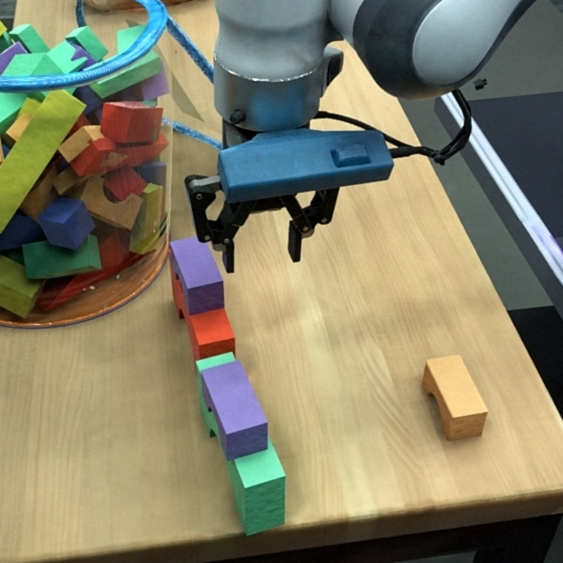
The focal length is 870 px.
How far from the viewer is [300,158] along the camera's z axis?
26.11 inches

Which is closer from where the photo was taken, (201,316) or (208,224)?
(208,224)

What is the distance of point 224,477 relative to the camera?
2.677ft

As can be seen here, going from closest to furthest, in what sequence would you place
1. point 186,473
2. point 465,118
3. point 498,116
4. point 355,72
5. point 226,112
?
point 465,118, point 226,112, point 186,473, point 355,72, point 498,116

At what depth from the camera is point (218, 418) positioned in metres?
0.733

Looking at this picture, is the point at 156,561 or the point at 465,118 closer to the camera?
the point at 465,118

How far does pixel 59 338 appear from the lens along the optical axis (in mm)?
943

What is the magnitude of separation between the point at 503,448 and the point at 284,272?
1.072ft

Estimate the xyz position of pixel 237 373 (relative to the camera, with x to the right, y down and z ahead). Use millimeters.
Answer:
(-39, 81, 763)

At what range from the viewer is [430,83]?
0.606m

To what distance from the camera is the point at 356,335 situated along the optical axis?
0.952 meters

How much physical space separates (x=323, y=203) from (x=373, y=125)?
1.650 feet

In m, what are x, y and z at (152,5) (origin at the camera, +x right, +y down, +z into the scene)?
(-0.141, -0.302, 0.939)

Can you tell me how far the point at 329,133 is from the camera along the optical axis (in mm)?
684

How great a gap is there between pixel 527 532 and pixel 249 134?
49.1 centimetres

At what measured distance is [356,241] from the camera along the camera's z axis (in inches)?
42.13

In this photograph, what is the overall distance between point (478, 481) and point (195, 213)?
36.2cm

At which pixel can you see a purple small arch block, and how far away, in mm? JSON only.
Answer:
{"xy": [198, 293], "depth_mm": 850}

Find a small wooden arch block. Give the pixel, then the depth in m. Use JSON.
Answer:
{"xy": [464, 420], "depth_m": 0.831}
